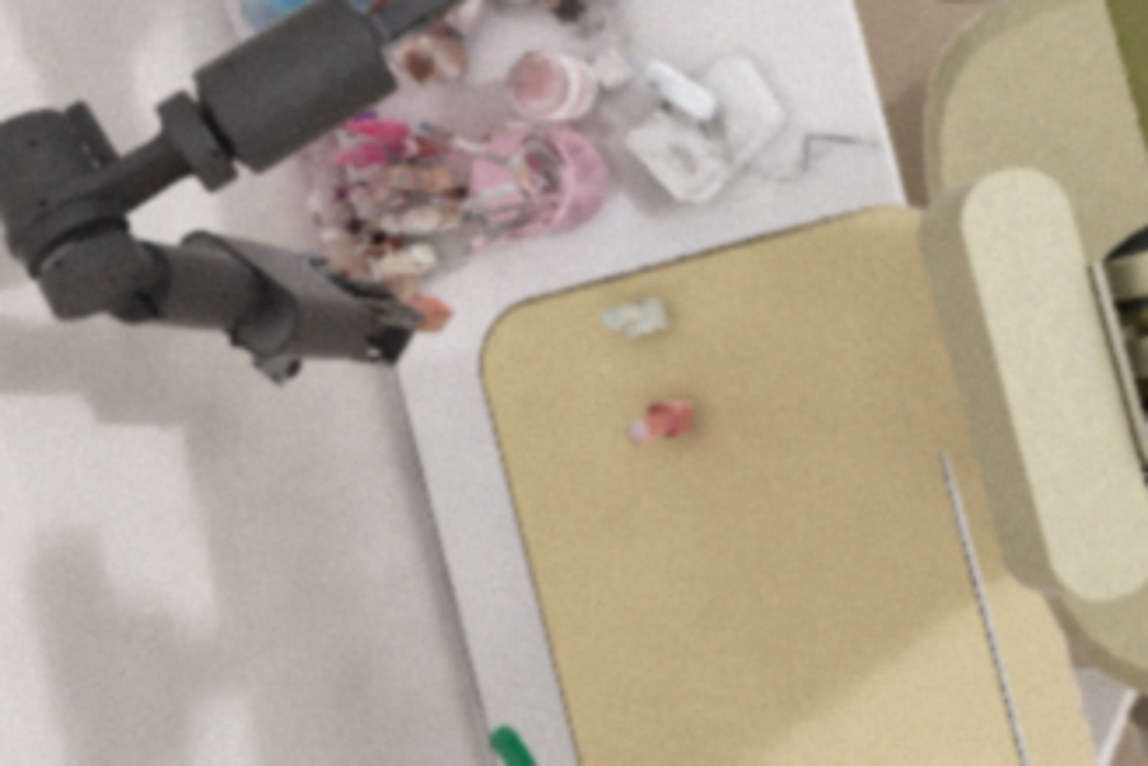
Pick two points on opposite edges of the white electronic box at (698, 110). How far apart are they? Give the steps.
Physical size ≈ 11.6 cm
Edges: (644, 165), (748, 61)
Size in pixels = √((748 − 644)² + (165 − 61)²) = 147 px
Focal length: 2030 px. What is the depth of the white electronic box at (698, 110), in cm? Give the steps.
Depth = focal length × physical size ÷ size in pixels = 2030 × 11.6 ÷ 147 = 160.2 cm
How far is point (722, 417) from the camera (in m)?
1.352
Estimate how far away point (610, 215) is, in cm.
165.6
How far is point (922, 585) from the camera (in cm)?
130.7
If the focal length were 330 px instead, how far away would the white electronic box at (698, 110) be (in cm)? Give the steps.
Depth = focal length × physical size ÷ size in pixels = 330 × 11.6 ÷ 147 = 26.0 cm
